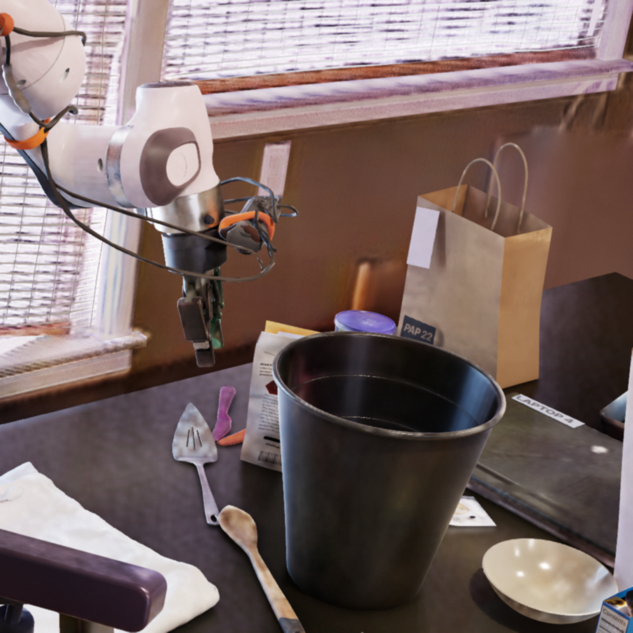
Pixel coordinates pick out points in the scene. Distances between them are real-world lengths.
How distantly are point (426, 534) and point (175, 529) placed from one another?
0.347 meters

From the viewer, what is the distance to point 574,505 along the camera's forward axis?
2.133 metres

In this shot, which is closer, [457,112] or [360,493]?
[360,493]

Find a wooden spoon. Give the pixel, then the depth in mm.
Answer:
[243,535], 1965 mm

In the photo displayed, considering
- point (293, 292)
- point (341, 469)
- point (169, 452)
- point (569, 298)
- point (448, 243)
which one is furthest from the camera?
point (293, 292)

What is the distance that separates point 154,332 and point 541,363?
2.787ft

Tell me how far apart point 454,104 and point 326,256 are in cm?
45.0

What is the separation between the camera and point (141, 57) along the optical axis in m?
2.777

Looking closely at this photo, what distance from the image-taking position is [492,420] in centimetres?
177.1

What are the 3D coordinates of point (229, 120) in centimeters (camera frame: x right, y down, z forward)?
(-16.9, -38.1, 297.1)

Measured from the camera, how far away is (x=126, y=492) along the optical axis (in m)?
2.035

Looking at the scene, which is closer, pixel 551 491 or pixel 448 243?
pixel 551 491

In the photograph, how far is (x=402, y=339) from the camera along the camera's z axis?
1.950m

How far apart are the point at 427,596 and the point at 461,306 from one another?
696mm

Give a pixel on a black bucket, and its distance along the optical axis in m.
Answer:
[407,405], 1.964 m

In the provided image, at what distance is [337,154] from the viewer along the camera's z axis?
3.259 metres

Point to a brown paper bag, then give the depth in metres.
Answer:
(450,286), 2.505 metres

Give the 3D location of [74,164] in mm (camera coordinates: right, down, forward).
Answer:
(-276, -174, 1747)

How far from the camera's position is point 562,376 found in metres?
2.595

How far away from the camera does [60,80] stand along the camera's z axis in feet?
5.043

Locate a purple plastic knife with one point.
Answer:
(225, 397)

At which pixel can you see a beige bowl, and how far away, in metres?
(543, 577), 1.968 metres
